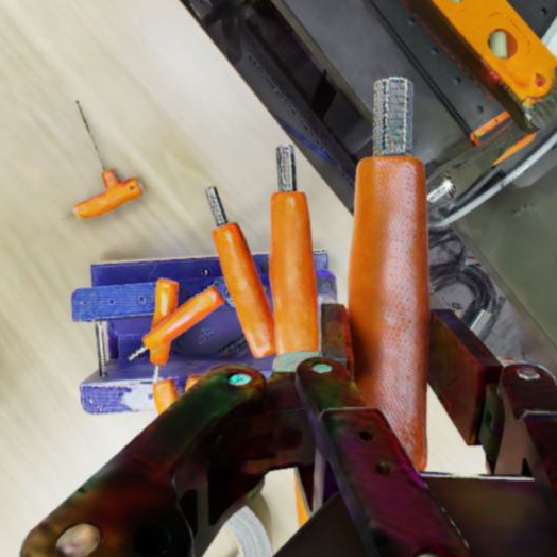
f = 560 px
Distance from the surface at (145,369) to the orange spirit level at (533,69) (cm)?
34.8 cm.
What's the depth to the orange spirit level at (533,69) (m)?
0.355 m.
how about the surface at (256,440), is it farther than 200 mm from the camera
No.
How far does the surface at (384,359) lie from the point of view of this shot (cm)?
15.8 cm.
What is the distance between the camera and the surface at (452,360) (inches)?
5.9 in.
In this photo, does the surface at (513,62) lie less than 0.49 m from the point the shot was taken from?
Yes.
